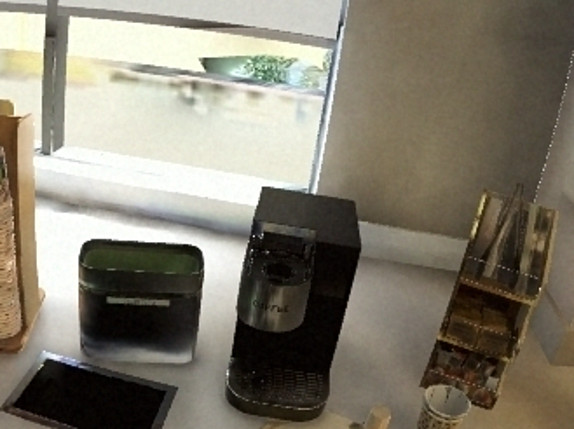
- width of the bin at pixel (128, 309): 9.2 inches
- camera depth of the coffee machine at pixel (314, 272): 38.5 inches
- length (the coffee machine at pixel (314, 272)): 17.8 inches
